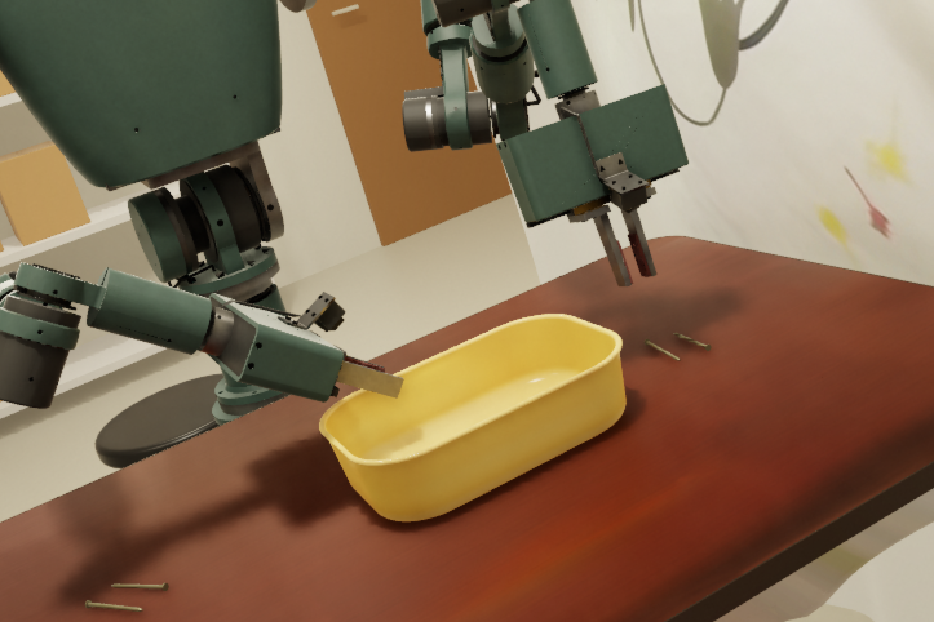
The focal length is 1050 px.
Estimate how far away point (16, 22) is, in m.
1.058
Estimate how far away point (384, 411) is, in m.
0.910
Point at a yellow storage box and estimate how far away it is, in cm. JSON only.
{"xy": [457, 396], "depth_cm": 93.8}
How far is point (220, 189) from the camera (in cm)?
123.6
